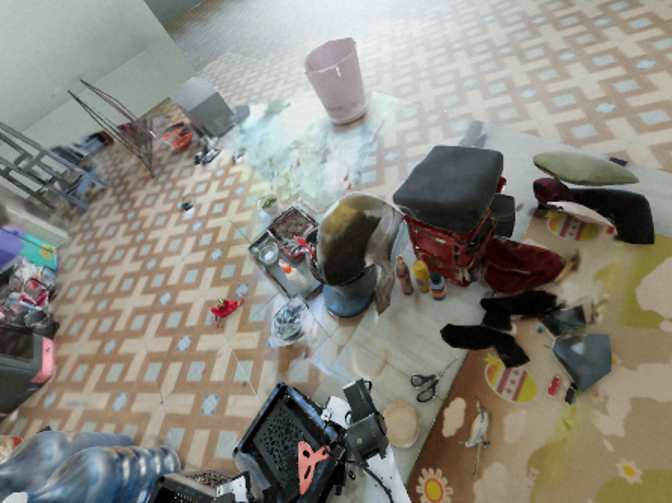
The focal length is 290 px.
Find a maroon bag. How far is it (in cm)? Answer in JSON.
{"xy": [513, 276], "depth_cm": 111.2}
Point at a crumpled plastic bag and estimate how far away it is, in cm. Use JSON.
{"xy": [291, 326], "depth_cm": 126.3}
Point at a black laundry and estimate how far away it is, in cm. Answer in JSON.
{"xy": [547, 304], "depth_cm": 107.7}
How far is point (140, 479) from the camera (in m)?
1.041
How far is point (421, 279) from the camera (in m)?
1.172
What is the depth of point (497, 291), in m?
1.155
